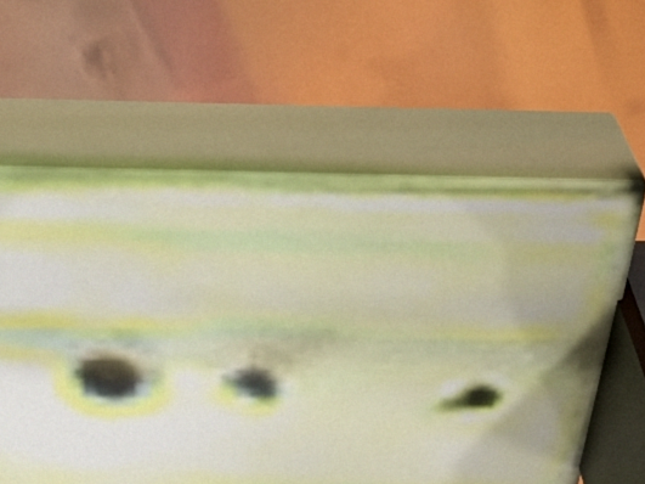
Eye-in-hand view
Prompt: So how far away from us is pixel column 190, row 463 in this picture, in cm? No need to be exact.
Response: roughly 13cm

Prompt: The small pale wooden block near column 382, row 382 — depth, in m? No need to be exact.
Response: roughly 0.13m

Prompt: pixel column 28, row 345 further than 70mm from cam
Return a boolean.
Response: true

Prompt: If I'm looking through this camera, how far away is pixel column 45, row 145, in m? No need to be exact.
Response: roughly 0.11m

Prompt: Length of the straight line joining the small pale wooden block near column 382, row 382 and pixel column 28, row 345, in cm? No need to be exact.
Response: roughly 3cm

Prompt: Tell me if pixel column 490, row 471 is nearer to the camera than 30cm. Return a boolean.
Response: true

